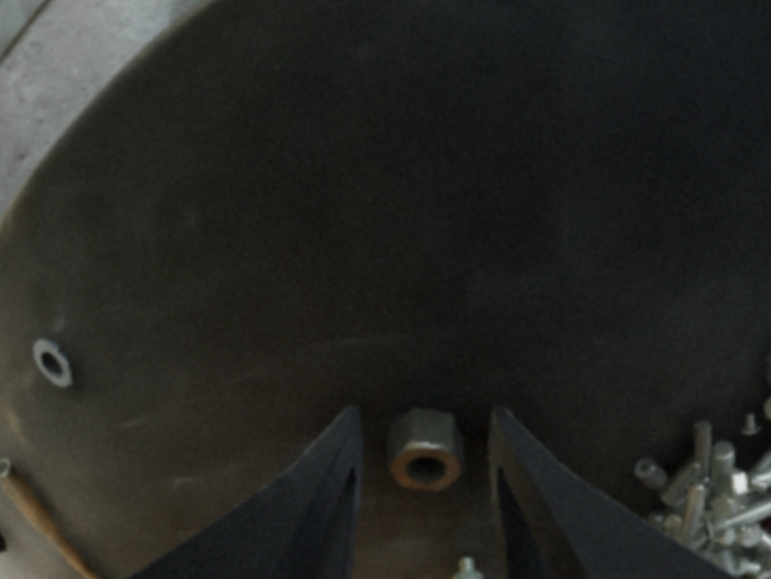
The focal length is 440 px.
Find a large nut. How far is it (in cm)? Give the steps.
Pixel: (423, 430)
Edges: (387, 448), (463, 448)
Size in pixels = 463 - 387 = 76 px
True size ≈ 1.8 cm
Depth = focal length · true size / size in pixels = 440 · 1.8 / 76 = 10.4 cm
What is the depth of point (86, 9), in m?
0.816
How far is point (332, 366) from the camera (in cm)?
10.2
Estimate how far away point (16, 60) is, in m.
0.835
